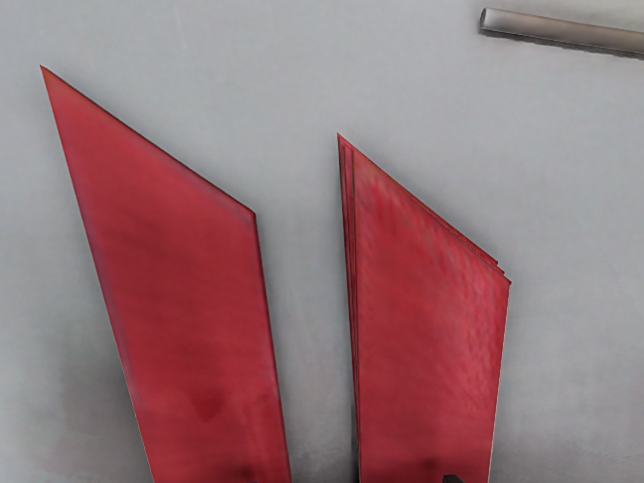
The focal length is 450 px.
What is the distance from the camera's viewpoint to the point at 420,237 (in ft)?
0.293

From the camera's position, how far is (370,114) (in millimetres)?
91

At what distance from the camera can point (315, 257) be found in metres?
0.098

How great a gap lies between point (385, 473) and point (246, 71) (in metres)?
0.094

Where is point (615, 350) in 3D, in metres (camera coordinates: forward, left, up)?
(0.105, -0.073, -0.027)

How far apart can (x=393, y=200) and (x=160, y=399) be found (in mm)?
68

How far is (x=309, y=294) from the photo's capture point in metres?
0.100

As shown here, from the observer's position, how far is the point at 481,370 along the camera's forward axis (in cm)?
9.7

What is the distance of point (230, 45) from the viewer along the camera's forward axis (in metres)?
0.088

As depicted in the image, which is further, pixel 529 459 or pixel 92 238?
pixel 529 459

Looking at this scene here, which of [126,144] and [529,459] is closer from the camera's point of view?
[126,144]

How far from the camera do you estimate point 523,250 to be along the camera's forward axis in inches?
3.86

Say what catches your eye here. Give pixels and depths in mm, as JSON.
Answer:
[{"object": "red strips", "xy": [416, 304], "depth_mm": 93}]

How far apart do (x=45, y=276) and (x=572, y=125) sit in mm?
113

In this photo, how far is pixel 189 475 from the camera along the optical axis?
0.351 feet

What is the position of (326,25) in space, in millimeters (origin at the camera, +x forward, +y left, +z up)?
(87, -1, 39)
